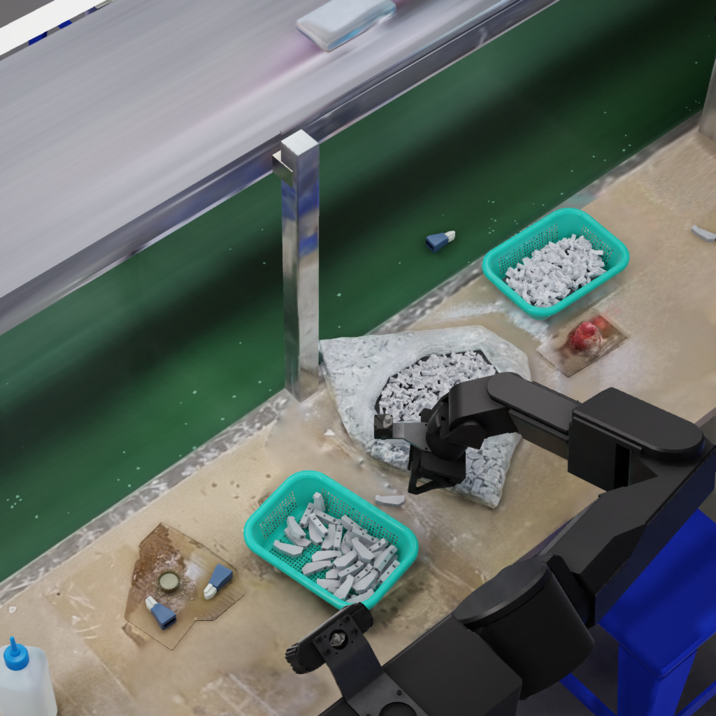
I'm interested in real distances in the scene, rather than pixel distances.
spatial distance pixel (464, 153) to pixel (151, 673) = 1.1 metres
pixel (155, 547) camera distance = 2.6 metres
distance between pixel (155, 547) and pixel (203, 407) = 0.3 metres
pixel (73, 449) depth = 2.7 metres
